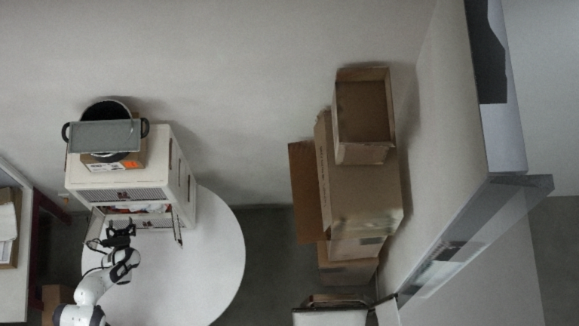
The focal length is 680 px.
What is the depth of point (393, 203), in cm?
291.5
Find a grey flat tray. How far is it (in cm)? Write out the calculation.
Position in the image: (111, 141)
Endpoints: (68, 137), (140, 134)
Span in pixels = sqrt((140 - 68)^2 + (137 - 134)^2) = 72 px
True span: about 30.0 cm
Depth = focal length * true span / span in pixels = 680 * 30.0 / 72 = 283.3 cm
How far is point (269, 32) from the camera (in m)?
2.472
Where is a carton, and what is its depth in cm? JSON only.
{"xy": [359, 135], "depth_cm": 272.1}
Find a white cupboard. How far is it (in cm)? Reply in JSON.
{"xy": [173, 217], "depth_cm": 330.6}
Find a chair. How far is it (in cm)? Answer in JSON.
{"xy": [320, 318], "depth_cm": 380.3}
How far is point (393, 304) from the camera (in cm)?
350.8
